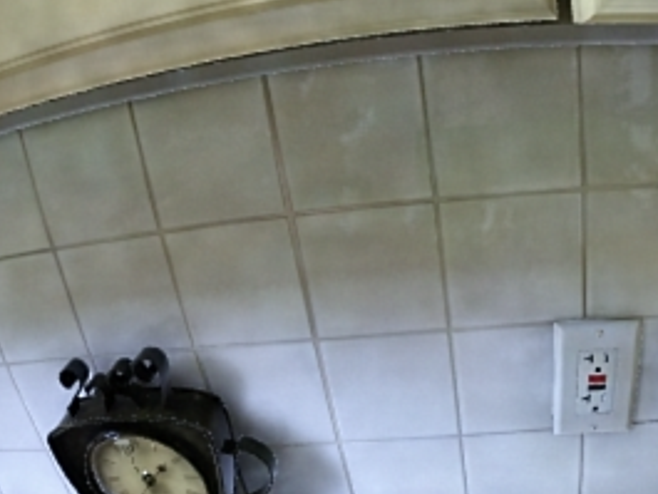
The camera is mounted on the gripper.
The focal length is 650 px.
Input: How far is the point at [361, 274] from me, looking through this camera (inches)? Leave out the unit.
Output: 20.2
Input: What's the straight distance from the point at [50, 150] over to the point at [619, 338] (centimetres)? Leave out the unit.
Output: 49.3
